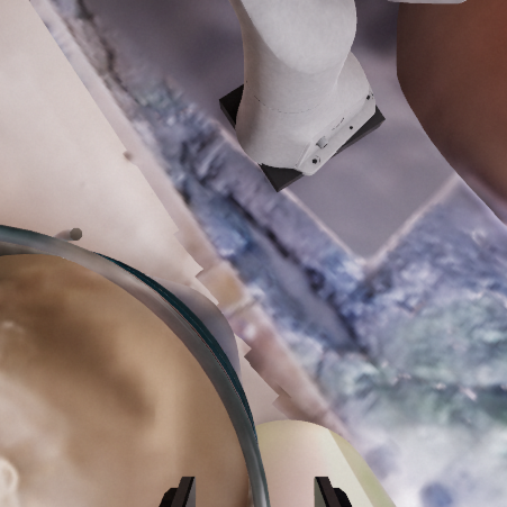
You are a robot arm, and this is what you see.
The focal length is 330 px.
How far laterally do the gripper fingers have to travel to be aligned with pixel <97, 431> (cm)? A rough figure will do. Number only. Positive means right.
-10

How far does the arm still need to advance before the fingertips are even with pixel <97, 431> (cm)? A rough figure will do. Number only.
3

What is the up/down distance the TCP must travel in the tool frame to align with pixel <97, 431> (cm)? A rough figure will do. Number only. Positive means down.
-2

